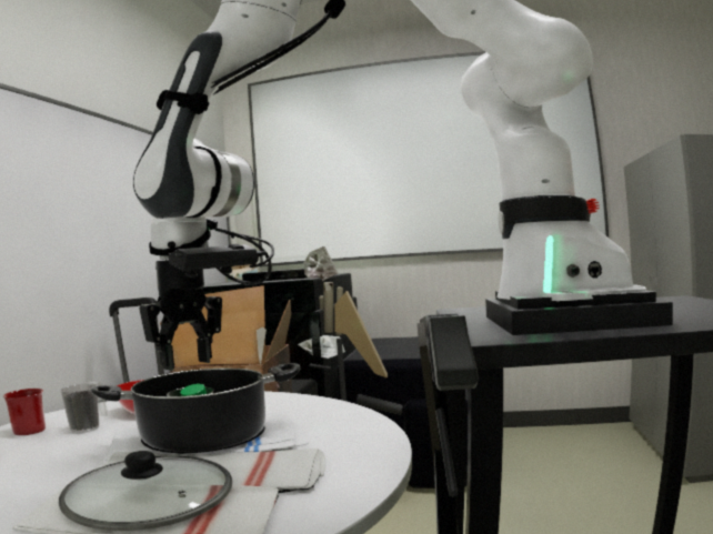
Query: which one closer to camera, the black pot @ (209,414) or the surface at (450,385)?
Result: the surface at (450,385)
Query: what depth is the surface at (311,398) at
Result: about 1198 millimetres
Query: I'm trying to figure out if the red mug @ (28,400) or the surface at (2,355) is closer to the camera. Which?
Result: the red mug @ (28,400)
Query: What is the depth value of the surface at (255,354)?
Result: about 1481 millimetres
